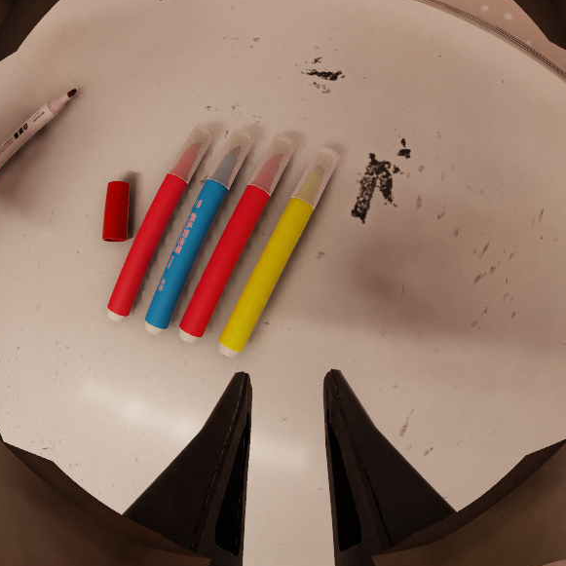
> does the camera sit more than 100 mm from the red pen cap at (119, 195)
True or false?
True.
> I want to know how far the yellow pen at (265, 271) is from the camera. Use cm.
Maybe 16.3 cm.
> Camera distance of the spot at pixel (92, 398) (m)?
Around 0.182 m.
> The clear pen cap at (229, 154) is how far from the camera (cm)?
That's 16.2 cm.
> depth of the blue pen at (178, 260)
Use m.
I'd estimate 0.164 m.
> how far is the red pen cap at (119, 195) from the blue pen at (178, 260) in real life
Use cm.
Looks like 6.2 cm.
